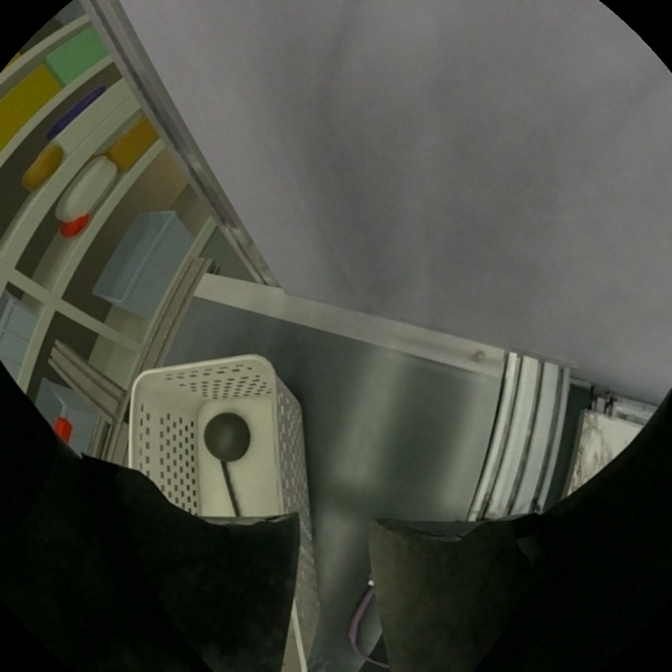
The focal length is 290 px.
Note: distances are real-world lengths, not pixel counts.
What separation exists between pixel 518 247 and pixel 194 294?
1.413 feet

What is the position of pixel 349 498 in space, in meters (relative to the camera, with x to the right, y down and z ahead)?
(0.014, 0.173, 0.280)

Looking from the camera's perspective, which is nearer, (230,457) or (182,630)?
(182,630)

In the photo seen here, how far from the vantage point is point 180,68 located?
0.370 ft

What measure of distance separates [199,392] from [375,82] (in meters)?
0.337

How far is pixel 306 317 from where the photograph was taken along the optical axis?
0.368 metres

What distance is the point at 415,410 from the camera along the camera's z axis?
0.302 meters

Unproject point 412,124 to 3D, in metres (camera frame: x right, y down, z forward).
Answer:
(0.040, -0.112, 0.124)

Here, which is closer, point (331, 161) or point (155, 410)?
point (331, 161)

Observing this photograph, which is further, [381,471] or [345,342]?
[345,342]

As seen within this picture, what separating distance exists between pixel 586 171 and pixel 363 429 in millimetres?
298

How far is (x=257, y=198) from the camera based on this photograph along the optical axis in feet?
0.735

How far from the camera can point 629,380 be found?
236 mm

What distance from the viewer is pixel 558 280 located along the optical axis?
0.581 feet

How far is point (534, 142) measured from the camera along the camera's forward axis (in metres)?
0.101

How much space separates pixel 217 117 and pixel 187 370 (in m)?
0.221

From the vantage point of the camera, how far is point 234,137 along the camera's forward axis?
0.166 metres
